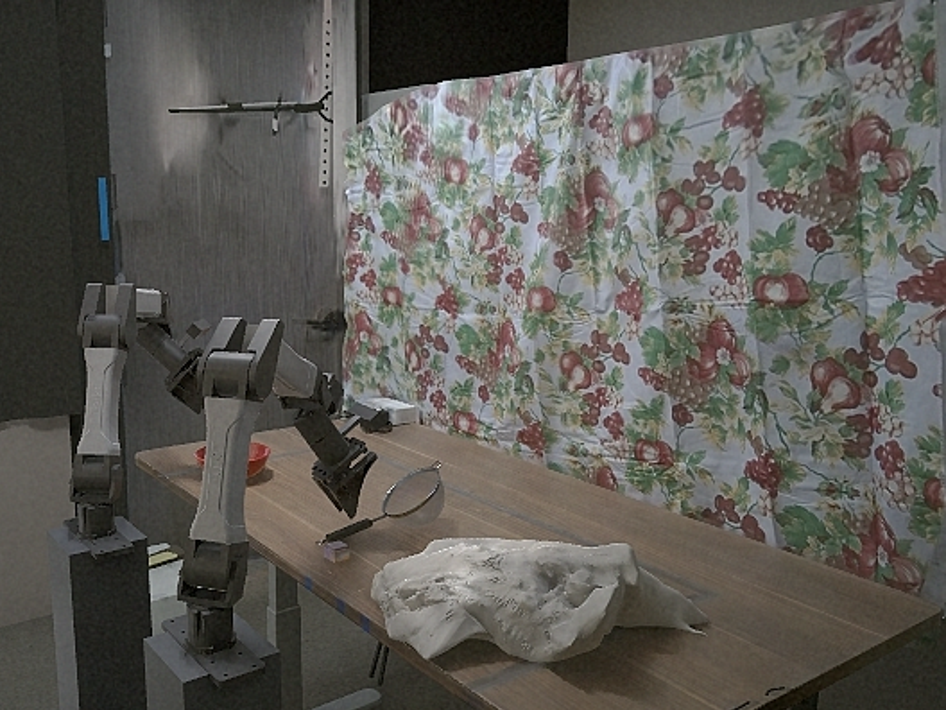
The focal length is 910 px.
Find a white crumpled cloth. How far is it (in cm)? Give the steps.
Position in the image: (520, 603)
Endpoints: (371, 595), (696, 606)
Size in pixels = √((696 − 371)² + (606 − 595)²) = 325 px
Real size ≈ 46.4 cm
Depth = focal length × real size ÷ size in pixels = 910 × 46.4 ÷ 325 = 129.9 cm
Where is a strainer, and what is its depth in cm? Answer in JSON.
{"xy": [407, 501], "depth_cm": 172.4}
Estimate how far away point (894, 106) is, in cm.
134.1
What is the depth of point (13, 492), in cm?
310.7
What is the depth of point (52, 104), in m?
2.94
